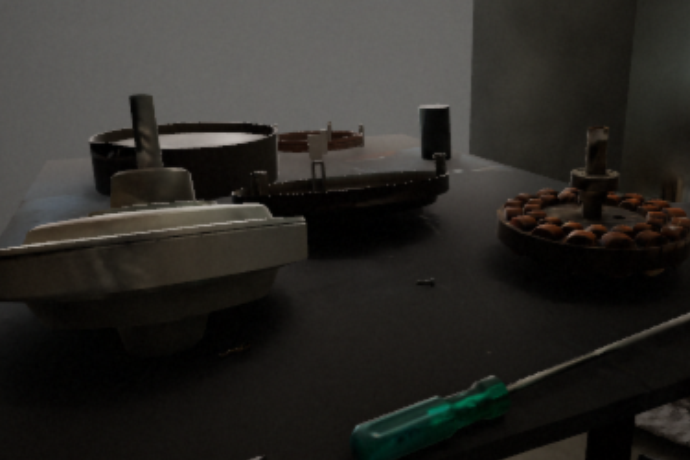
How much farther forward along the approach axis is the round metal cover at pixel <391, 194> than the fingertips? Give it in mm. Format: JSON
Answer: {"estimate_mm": 310}
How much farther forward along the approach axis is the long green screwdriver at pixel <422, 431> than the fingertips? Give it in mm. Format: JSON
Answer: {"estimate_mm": 87}
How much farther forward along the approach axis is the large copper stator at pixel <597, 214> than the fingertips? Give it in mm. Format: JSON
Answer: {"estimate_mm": 281}
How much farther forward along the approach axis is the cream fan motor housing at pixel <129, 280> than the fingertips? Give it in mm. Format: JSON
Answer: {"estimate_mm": 103}
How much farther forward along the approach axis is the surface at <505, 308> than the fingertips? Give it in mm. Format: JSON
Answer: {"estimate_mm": 233}
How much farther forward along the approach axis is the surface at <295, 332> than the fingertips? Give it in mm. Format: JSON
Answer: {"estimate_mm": 201}
